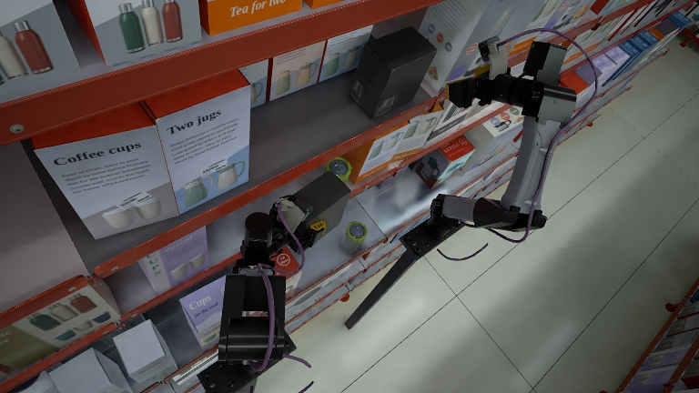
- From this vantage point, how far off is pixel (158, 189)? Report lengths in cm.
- roughly 68.0 centimetres
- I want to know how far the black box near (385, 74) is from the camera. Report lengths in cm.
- roughly 88.9 centimetres
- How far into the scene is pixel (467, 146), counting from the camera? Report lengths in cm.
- roughly 165.6 centimetres
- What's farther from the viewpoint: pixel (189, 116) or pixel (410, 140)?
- pixel (410, 140)
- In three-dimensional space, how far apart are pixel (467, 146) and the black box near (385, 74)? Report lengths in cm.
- roughly 86.3 centimetres
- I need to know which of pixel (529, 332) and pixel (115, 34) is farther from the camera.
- pixel (529, 332)
